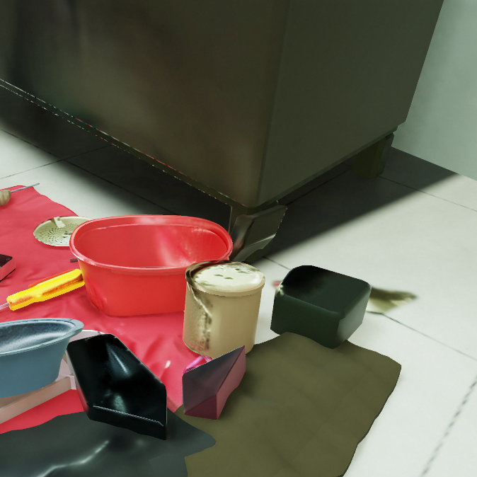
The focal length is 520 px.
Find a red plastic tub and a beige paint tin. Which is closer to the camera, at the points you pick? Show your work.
Red plastic tub: at (120, 250), depth ≈ 67.6 cm
Beige paint tin: at (224, 330), depth ≈ 55.3 cm
Compare the depths: 55.3 < 67.6
Closer to the camera: beige paint tin
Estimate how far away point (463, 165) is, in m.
1.081
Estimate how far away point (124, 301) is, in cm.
60.6
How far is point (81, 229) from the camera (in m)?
0.625
